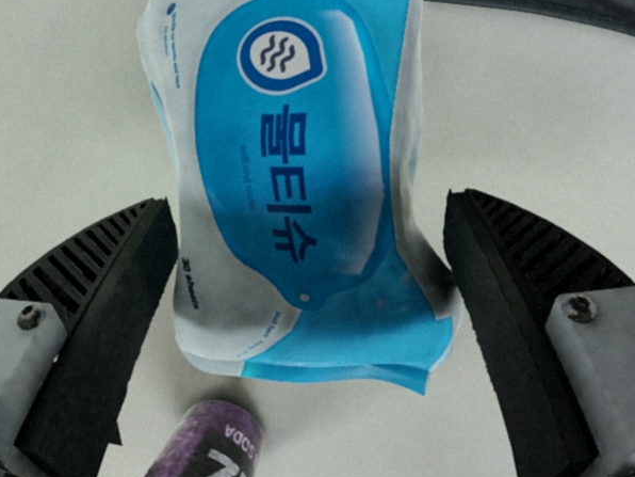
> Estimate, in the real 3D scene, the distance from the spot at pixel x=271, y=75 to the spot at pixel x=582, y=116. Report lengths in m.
0.234 meters.
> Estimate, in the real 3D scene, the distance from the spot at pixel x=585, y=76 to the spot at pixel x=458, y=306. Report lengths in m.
0.217 meters.
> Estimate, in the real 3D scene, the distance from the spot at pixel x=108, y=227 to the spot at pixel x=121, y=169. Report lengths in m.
0.146 meters.
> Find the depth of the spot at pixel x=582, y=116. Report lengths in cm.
22.2 centimeters.
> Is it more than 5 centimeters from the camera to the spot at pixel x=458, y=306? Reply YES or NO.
YES.
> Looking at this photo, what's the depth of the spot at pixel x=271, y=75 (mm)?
85 millimeters.
